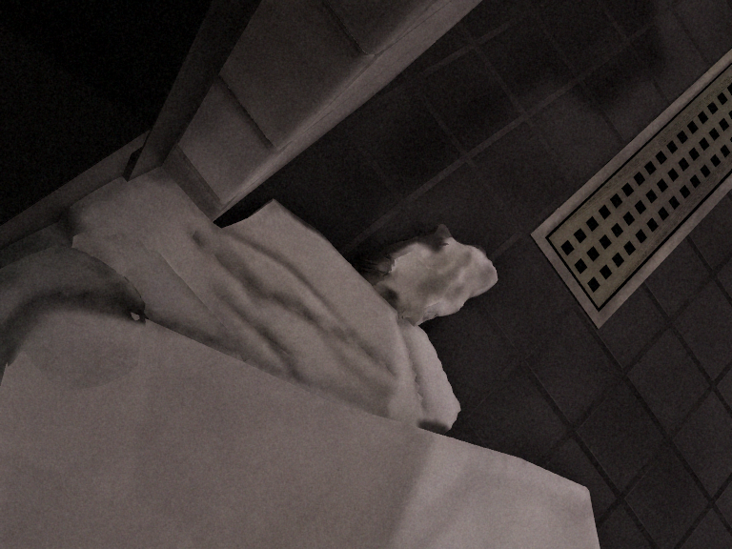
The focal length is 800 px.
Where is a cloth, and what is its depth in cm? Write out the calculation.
Pixel: (76, 302)
Edges: (74, 247), (74, 389)
Apparent size = 389 - 247 = 142 px
True size ≈ 5.7 cm
Depth = focal length · true size / apparent size = 800 · 5.7 / 142 = 32.1 cm
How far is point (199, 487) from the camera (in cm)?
31.3
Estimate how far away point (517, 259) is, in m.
0.464
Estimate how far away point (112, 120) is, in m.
0.248
